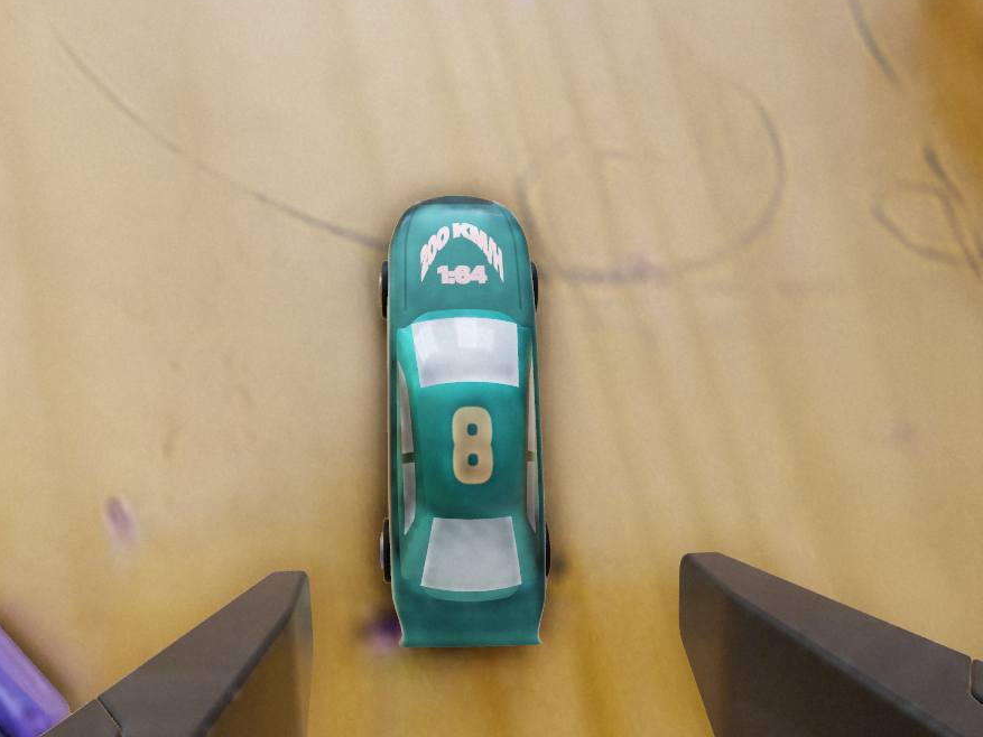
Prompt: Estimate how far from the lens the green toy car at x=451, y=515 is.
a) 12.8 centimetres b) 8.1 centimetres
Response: a

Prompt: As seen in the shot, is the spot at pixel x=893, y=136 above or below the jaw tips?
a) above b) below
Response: a

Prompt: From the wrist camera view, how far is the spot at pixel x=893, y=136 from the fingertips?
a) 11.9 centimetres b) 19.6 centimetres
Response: a

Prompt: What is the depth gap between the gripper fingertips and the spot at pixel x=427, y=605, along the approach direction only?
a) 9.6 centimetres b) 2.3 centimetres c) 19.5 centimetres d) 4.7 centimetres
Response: b

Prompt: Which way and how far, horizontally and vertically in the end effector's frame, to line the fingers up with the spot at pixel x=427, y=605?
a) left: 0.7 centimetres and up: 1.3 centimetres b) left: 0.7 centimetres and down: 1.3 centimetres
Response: b

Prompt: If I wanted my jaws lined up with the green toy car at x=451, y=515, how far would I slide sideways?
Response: Left: 0.4 centimetres

